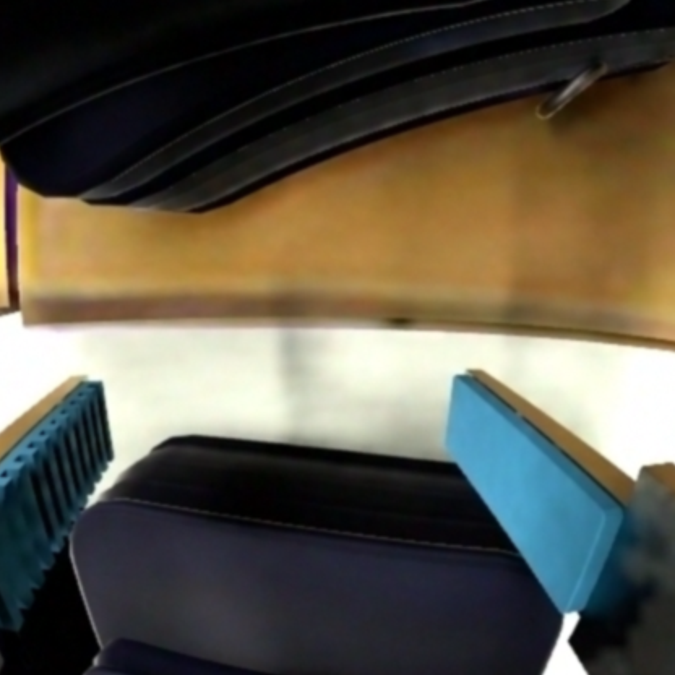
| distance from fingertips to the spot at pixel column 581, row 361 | 0.10 meters |
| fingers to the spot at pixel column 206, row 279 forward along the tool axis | 0.06 meters |
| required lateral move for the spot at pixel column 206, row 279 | left |
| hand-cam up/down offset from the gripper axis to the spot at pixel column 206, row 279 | up 0.02 meters |
